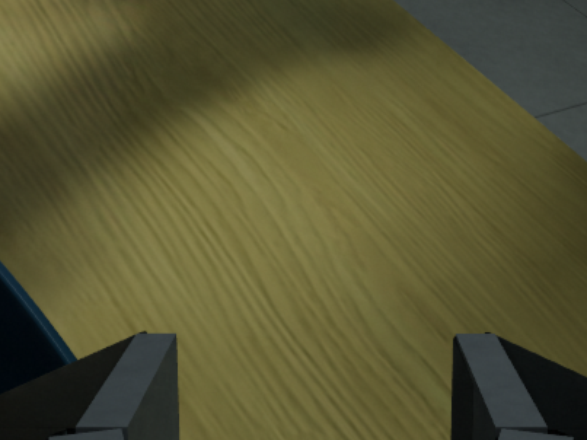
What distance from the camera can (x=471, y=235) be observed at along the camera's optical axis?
0.504 meters

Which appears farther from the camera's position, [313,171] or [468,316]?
[313,171]

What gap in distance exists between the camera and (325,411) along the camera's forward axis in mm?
400

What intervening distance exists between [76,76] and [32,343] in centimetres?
25.0

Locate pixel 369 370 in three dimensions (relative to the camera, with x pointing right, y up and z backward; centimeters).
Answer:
(3.3, -6.6, -42.1)

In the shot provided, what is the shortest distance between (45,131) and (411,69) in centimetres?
24.1

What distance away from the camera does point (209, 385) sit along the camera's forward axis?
1.309 ft

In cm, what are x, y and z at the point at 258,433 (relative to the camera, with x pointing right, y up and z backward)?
(-1.4, -8.5, -38.6)

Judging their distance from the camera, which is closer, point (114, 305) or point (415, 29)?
point (114, 305)

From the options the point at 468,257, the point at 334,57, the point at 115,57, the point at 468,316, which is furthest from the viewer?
the point at 334,57

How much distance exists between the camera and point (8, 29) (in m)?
0.563

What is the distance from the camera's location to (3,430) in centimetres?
11.3

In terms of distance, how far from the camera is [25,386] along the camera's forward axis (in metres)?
0.127

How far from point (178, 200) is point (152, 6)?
0.611ft

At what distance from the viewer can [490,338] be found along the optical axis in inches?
5.64

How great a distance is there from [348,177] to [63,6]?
0.214 metres

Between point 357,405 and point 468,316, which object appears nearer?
point 357,405

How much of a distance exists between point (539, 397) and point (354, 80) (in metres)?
0.486

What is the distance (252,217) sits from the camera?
482mm

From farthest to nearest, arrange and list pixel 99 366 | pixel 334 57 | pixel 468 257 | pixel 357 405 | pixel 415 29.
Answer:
1. pixel 415 29
2. pixel 334 57
3. pixel 468 257
4. pixel 357 405
5. pixel 99 366

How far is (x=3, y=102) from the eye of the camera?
512 millimetres

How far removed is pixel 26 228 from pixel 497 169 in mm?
265

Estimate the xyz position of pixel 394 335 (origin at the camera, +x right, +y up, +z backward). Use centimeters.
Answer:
(4.6, -5.3, -44.0)
